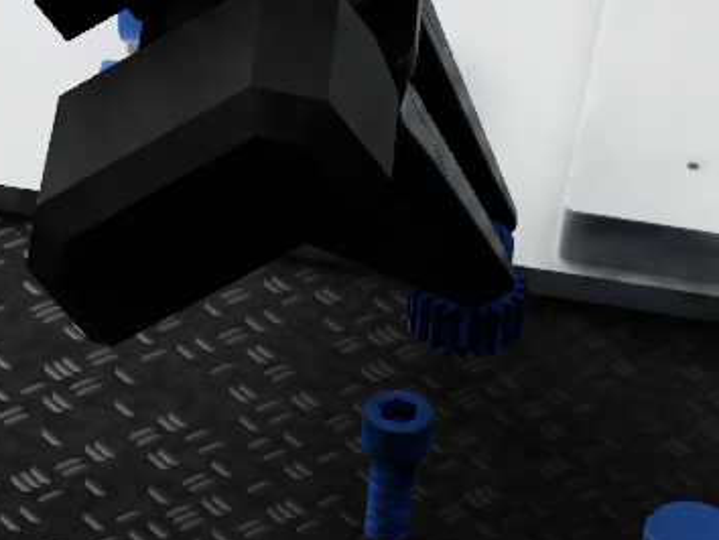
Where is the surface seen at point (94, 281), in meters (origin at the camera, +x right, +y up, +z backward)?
(-0.044, -0.002, -0.690)

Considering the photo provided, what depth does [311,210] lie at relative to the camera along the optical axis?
67.9 centimetres

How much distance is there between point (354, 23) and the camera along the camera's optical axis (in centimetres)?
70.0

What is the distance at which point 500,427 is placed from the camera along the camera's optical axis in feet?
2.645

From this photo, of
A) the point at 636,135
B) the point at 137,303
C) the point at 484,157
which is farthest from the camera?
the point at 636,135

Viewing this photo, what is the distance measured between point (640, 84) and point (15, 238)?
13.5 centimetres

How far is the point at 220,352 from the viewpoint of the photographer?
0.818 m

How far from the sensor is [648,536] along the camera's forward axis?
0.703 m

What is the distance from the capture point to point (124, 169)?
682mm

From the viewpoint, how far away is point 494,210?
798 mm

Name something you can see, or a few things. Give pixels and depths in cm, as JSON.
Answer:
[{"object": "small blue fastener", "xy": [382, 435], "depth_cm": 75.5}]

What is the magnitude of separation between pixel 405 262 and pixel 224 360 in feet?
0.185

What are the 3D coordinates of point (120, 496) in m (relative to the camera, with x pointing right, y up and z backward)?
(-0.045, -0.042, -0.780)

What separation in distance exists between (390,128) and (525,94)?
7.89 inches

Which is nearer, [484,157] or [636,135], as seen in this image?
[484,157]

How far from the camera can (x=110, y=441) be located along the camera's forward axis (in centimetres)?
79.3

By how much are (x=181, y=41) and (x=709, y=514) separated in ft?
0.394
